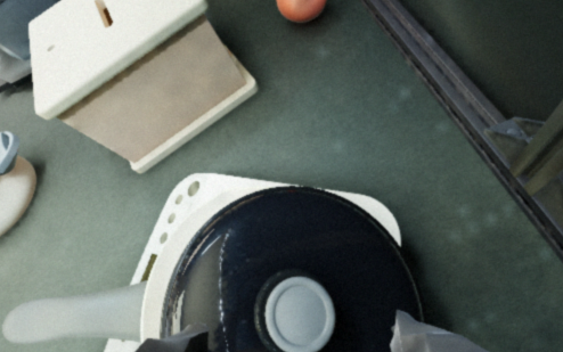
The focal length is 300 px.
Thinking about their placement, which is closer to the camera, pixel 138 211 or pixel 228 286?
pixel 228 286

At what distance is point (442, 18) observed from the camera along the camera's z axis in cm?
23.0

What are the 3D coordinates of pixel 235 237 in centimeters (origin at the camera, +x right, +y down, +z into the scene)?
(-2.2, 2.8, 14.2)

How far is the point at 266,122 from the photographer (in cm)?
27.9

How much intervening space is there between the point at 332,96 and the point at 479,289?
0.18m

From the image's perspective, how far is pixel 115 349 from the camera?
209 mm

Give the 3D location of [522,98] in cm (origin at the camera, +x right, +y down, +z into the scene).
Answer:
(15.1, -5.0, 18.9)

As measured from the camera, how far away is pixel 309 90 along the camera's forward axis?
0.28 metres

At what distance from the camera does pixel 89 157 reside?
33.4cm

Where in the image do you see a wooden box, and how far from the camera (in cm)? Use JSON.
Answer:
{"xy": [127, 49], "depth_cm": 20.6}

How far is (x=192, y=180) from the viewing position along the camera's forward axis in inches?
9.49

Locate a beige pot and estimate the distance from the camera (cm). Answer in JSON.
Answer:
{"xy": [0, 183], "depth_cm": 29.9}

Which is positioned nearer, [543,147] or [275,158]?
[543,147]

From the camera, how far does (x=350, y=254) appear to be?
14.3 cm

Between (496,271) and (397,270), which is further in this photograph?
(496,271)

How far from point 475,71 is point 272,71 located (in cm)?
17.6

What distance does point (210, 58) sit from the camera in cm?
24.9

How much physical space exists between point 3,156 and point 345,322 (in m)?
0.36

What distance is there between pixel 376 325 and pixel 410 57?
0.22 meters
